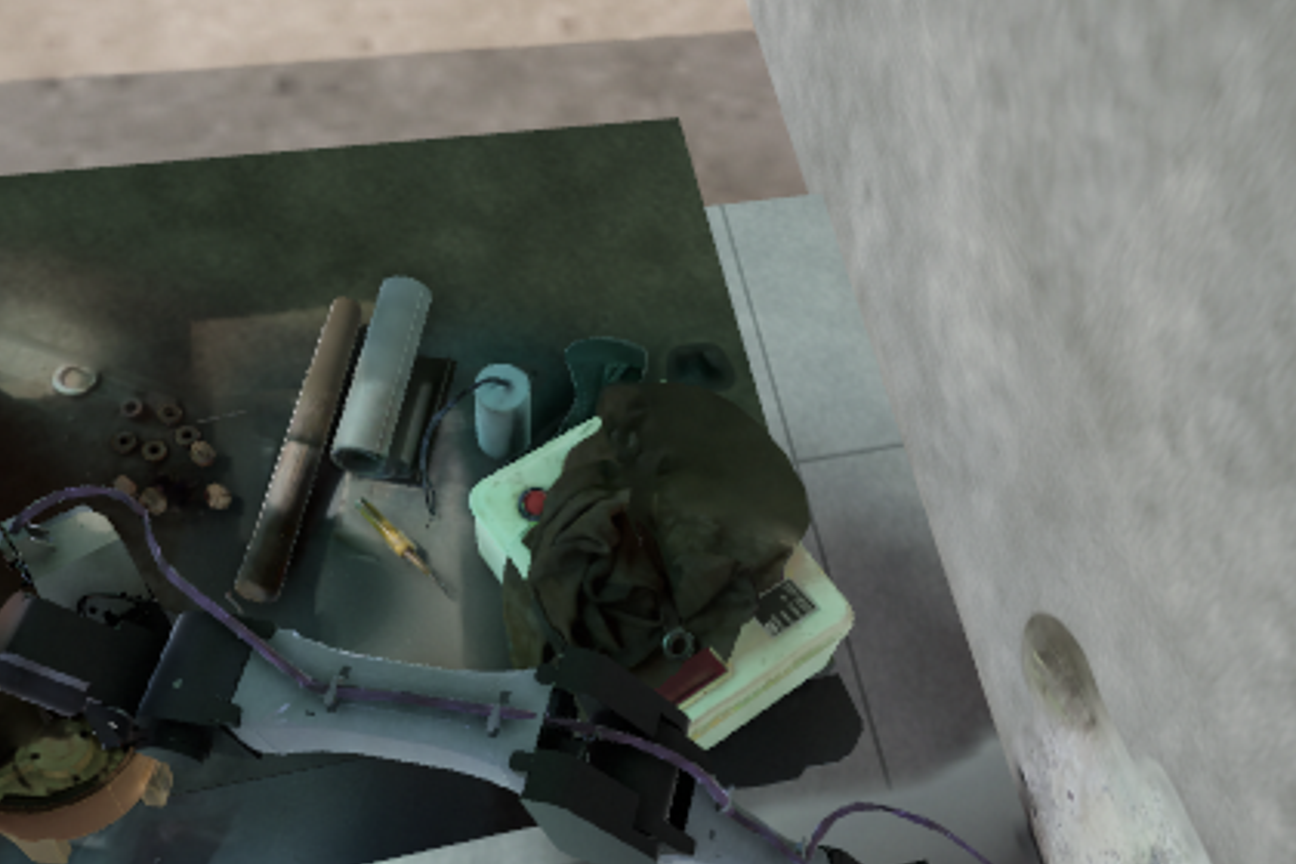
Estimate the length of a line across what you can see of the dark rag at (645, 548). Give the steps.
Physical size ≈ 19.6 cm
Endpoints: (546, 494), (756, 610)
Size in pixels = √((756 − 546)² + (610 − 494)²) = 240 px
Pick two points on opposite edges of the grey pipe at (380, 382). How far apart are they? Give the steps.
Physical size ≈ 19.5 cm
Endpoints: (353, 471), (412, 277)
Size in pixels = √((412 − 353)² + (471 − 277)²) = 203 px
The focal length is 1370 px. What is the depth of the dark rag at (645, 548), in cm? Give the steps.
Distance from the camera = focal length × physical size ÷ size in pixels = 1370 × 19.6 ÷ 240 = 111.9 cm
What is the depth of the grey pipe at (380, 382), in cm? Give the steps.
Distance from the camera = focal length × physical size ÷ size in pixels = 1370 × 19.5 ÷ 203 = 131.6 cm
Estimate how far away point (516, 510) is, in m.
1.15
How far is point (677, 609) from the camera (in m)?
1.12
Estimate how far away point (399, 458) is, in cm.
126.3
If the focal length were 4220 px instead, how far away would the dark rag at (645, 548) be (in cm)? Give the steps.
Distance from the camera = focal length × physical size ÷ size in pixels = 4220 × 19.6 ÷ 240 = 344.6 cm
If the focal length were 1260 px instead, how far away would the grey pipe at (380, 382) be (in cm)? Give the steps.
Distance from the camera = focal length × physical size ÷ size in pixels = 1260 × 19.5 ÷ 203 = 121.0 cm
